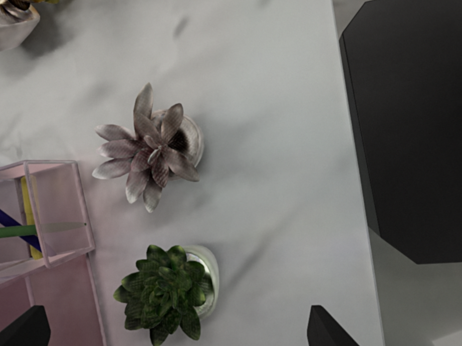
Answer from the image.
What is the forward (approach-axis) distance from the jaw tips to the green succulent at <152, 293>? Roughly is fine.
approx. 10 cm
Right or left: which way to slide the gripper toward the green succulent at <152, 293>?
left
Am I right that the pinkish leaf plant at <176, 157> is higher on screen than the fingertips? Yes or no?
yes
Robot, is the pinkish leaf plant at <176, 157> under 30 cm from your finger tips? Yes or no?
yes
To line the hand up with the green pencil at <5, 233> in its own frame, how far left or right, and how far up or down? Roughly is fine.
left by 17 cm; down by 9 cm
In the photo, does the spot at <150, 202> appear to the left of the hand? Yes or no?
yes
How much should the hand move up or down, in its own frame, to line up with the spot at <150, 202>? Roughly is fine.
down by 6 cm
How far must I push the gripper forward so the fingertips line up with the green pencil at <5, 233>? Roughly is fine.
approx. 15 cm
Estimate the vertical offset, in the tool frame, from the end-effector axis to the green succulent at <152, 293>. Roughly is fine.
down by 11 cm
